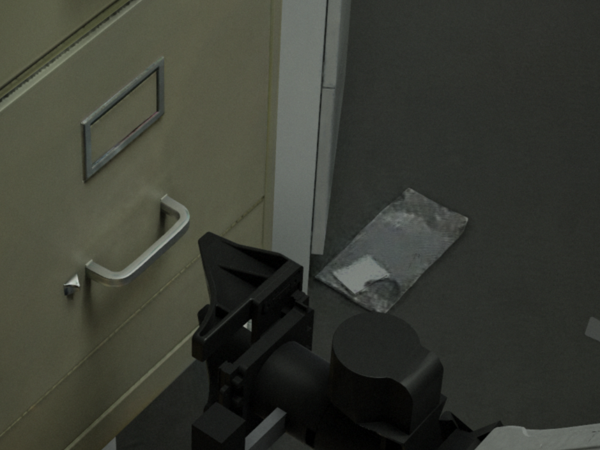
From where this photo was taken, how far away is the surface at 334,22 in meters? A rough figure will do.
2.7 m.
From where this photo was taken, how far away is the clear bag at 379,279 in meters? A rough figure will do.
3.1 m.
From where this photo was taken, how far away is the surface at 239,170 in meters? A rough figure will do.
1.7 m.
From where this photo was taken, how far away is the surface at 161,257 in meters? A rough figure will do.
1.6 m.
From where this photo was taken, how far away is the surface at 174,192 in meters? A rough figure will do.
1.6 m.
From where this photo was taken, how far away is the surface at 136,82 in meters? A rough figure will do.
1.5 m.
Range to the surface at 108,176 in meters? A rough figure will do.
1.5 m.
